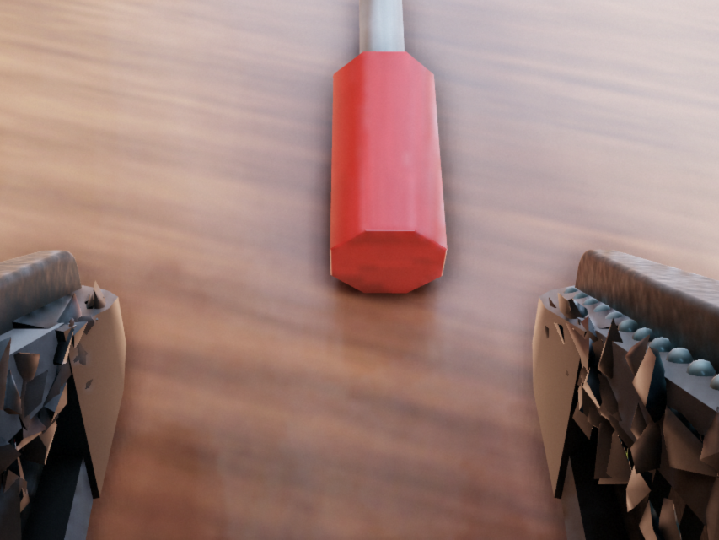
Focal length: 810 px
Q1. What is the direct line distance between the surface at [248, 537] and the surface at [386, 430]?
A: 0.02 meters B: 0.03 meters
A1. A: 0.02 meters

Q2. How far from the camera would you say the surface at [179, 464] is?
A: 0.09 meters B: 0.04 meters
A2. A: 0.09 meters

Q3. Estimate the real-world distance between the surface at [187, 30] and the surface at [175, 167]. No need to be exact.
A3. 0.03 meters

Q4. Let me know whether the surface at [187, 30] is farther from the camera than 0.3 meters.
A: No B: Yes
A4. A: No

Q5. The surface at [248, 537] vs the surface at [486, 170]: is the first one nearer the camera?
A: No B: Yes
A5. B: Yes

Q6. how far away is the surface at [458, 127] from the camera in this shot
A: 0.24 meters B: 0.11 meters C: 0.05 meters
A6. B: 0.11 meters

Q7. Depth to the surface at [386, 430], please.
A: 0.18 meters B: 0.09 meters
A7. B: 0.09 meters

Q8. What's the depth to the surface at [175, 167]?
A: 0.34 meters B: 0.16 meters C: 0.23 meters D: 0.11 meters
A8. D: 0.11 meters

